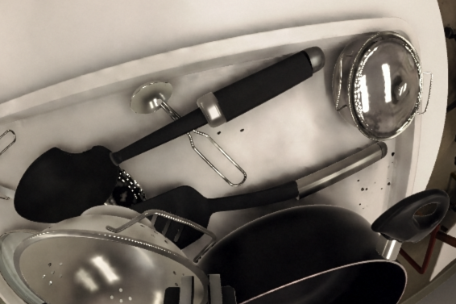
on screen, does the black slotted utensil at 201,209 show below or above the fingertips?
The black slotted utensil at 201,209 appears above the fingertips in the 2D image.
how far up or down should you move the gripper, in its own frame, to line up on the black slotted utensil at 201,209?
You'd move 1.6 inches down.
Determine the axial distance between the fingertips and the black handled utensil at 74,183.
Estimated 4.7 inches.
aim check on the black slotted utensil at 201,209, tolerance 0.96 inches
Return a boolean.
false
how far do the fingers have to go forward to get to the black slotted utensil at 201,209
Close to 5.0 inches.
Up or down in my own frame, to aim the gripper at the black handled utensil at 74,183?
Move the gripper down.
